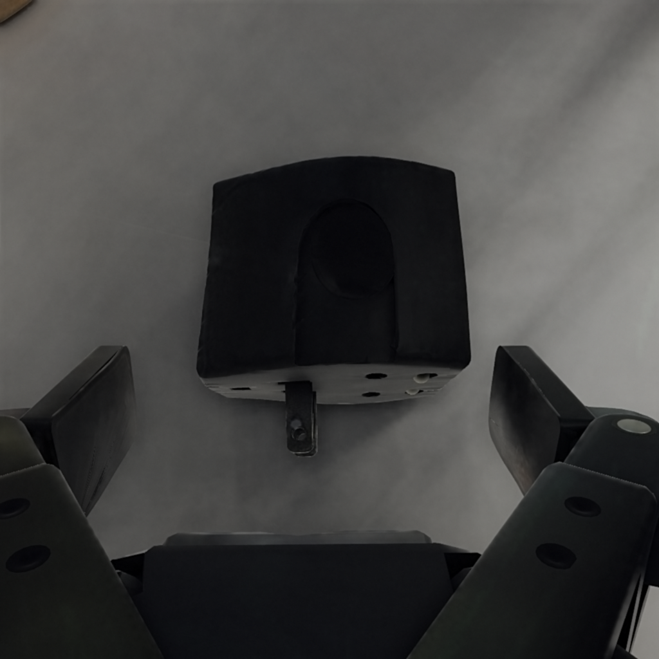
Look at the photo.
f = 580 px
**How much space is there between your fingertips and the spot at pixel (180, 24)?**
That's about 14.7 centimeters.

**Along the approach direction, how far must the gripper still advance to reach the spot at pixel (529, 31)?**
That'd be 10.8 centimeters.

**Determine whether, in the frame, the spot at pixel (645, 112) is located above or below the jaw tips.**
In the frame, the spot at pixel (645, 112) is above the jaw tips.

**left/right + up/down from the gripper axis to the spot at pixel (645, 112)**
Move the gripper 11.4 centimeters right and 6.2 centimeters up.

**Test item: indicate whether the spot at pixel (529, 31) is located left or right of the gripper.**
Right, judging by the image.

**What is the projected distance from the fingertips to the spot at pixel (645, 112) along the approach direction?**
Approx. 8.9 centimeters.

